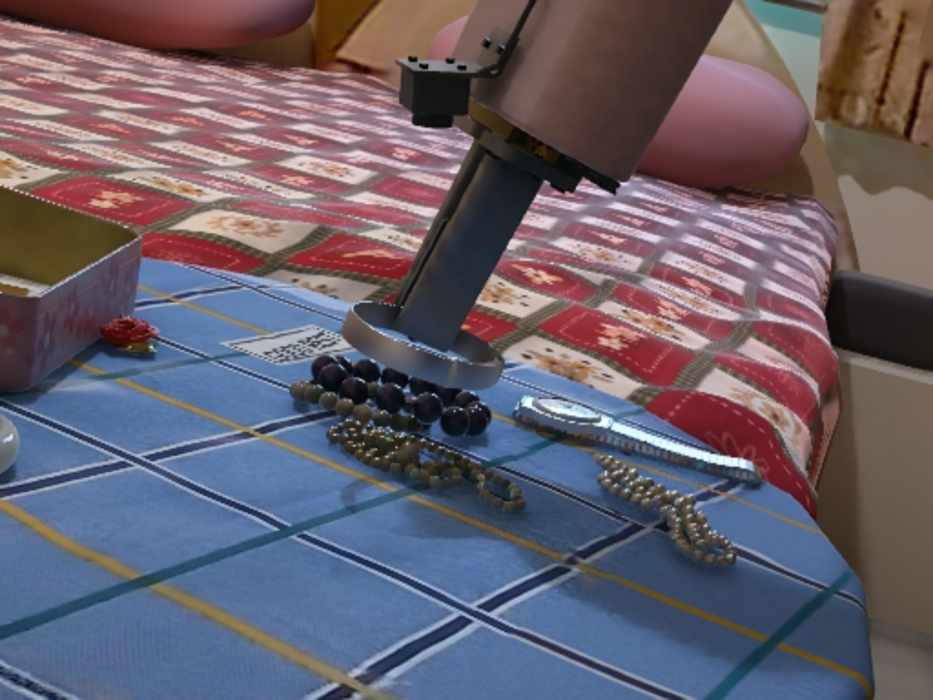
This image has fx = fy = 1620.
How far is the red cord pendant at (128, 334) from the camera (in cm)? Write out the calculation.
True span ≈ 2.3 cm
Edges: (100, 326), (147, 340)
Span in pixels = √((147 - 100)² + (340 - 326)²) = 49 px
Distance from the camera = focal length × true span / span in pixels = 1620 × 2.3 / 49 = 76.0 cm
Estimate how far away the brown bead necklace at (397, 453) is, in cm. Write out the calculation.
True span ≈ 9.1 cm
Edges: (327, 430), (522, 495)
Span in pixels = √((522 - 327)² + (495 - 430)²) = 206 px
Distance from the camera = focal length × true span / span in pixels = 1620 × 9.1 / 206 = 71.6 cm
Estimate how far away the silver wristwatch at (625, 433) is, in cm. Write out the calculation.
True span ≈ 12.4 cm
Edges: (517, 404), (759, 469)
Span in pixels = √((759 - 517)² + (469 - 404)²) = 251 px
Distance from the camera = focal length × true span / span in pixels = 1620 × 12.4 / 251 = 80.0 cm
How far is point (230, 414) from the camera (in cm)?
71.6
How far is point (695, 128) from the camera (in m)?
2.477
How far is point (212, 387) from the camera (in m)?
0.753
